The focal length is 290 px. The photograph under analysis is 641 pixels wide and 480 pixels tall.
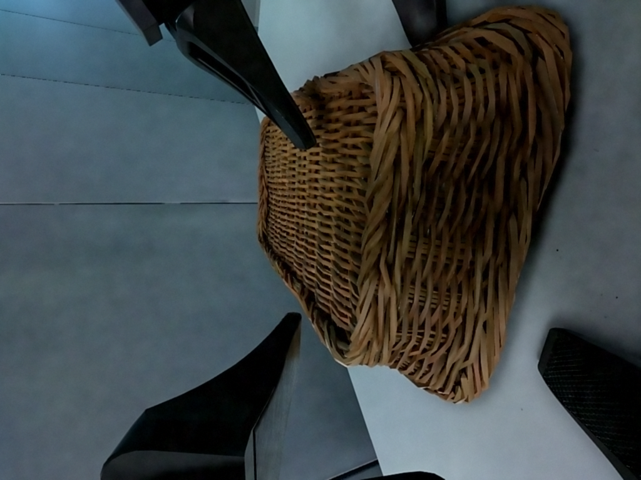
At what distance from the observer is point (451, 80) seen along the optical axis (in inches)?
4.29

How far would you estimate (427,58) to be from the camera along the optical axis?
114 mm

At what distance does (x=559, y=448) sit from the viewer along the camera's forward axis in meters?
0.118

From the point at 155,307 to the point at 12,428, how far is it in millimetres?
144

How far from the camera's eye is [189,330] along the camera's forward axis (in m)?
0.339

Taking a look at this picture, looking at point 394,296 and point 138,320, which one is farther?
point 138,320

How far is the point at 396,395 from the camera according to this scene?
0.221m

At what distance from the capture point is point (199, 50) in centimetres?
13.6

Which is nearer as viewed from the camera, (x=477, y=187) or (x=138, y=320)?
(x=477, y=187)

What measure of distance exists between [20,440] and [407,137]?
0.381 m

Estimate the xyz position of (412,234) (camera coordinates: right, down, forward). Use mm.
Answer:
(40, -3, 126)

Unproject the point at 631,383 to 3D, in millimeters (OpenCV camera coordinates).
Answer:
(93, 43, 85)

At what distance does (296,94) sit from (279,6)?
39.2 cm

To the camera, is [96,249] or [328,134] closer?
[328,134]

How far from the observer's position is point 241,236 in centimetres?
45.5

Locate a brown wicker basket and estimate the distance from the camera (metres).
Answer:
[343, 311], 0.163 metres

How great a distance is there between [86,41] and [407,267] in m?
1.101

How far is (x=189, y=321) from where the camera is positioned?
1.133 feet
